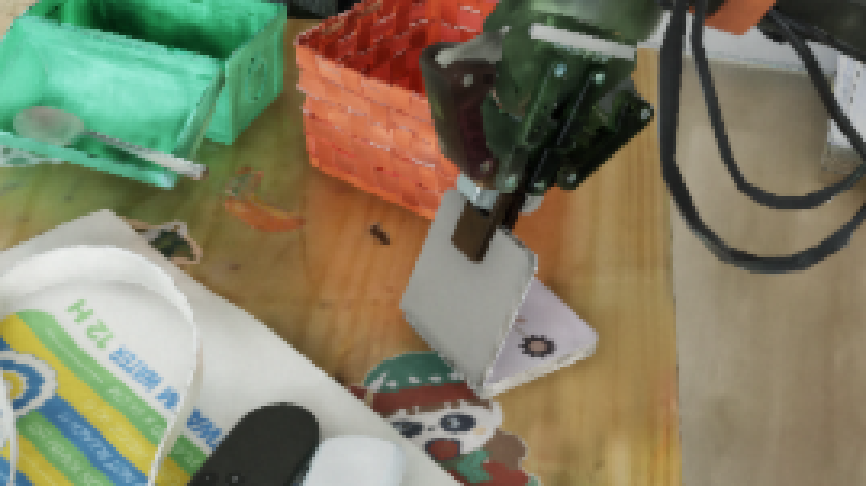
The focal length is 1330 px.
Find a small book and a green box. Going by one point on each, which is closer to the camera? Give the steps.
Small book: at (494, 352), depth ≈ 61.8 cm
Green box: at (185, 69), depth ≈ 77.0 cm
Compare the depths: 61.8 < 77.0
Closer: small book
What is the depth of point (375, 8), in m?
0.774
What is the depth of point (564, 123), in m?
0.599
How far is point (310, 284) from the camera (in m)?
0.697
